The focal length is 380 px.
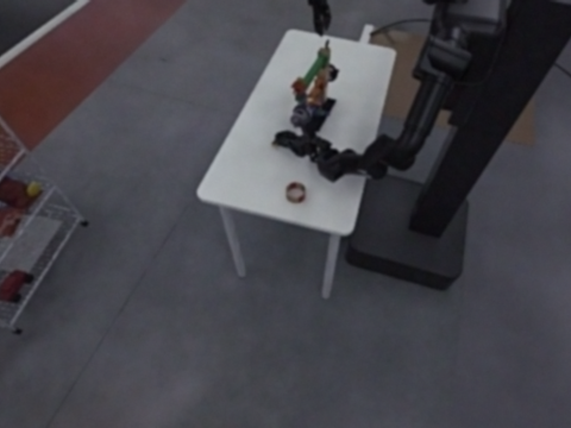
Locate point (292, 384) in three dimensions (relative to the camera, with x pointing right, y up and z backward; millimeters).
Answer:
(34, -800, -1790)

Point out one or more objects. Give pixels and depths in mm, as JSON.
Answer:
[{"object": "red marbled slab", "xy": [5, 221], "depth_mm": 1817}, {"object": "red toy car", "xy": [7, 291], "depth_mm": 1917}, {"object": "long green beam", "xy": [315, 67], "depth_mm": 1478}]

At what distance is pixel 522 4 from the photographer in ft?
3.30

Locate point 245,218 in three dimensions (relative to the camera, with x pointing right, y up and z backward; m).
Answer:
(-0.235, -0.025, -2.333)

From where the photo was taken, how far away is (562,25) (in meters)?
1.01

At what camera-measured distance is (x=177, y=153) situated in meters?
2.65

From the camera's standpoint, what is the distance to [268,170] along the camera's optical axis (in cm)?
150.7

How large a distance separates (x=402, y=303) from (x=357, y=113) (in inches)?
40.31

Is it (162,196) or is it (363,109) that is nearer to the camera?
(363,109)

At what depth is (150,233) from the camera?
7.531ft

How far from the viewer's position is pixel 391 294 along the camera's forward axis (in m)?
2.02

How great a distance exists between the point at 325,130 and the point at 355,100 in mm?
249

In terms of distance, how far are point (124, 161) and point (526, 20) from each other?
2371 millimetres

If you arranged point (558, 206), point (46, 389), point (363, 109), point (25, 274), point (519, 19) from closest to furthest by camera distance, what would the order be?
point (519, 19) < point (363, 109) < point (46, 389) < point (25, 274) < point (558, 206)

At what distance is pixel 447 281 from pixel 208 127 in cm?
190.4

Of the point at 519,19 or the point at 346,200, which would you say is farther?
the point at 346,200

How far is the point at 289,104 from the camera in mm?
1731

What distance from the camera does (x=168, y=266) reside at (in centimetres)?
216.8
